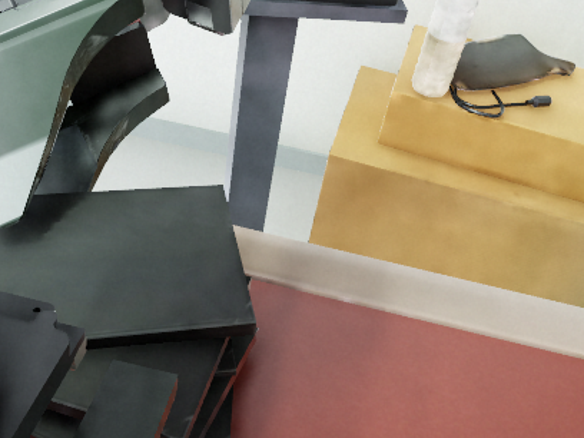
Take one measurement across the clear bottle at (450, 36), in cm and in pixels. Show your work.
True size ≈ 5.9 cm
Opposite edges: (428, 29), (465, 42)
Apparent size = √((465 - 428)² + (42 - 29)²) = 39 px
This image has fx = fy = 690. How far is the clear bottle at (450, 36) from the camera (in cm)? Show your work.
Distance from the camera = focal length × true size / apparent size = 690 × 5.9 / 39 = 104.4 cm
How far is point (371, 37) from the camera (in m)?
1.410
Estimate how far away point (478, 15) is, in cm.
133.8
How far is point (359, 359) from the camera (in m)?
0.333
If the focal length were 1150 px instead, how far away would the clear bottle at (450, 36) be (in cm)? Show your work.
Distance from the camera = focal length × true size / apparent size = 1150 × 5.9 / 39 = 174.0 cm
